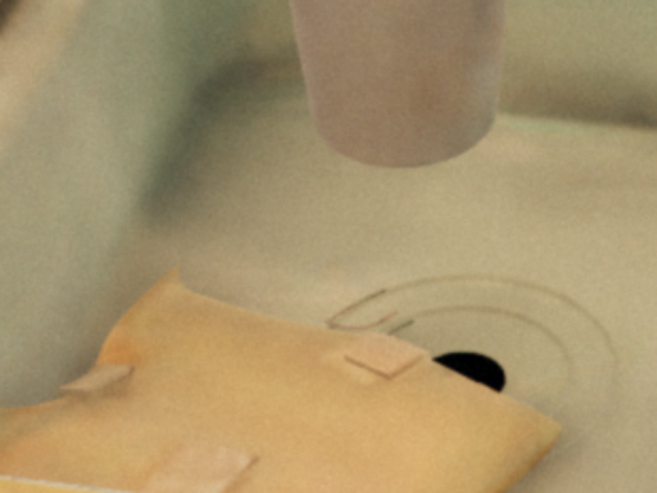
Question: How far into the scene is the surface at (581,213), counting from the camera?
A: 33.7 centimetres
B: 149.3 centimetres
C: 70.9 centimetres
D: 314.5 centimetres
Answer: C

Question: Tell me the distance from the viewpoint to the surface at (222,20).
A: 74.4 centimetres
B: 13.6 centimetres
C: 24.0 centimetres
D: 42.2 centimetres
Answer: A

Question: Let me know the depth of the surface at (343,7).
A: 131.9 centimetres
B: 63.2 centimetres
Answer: B

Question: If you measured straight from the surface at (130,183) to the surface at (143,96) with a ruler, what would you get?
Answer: 1.9 centimetres.

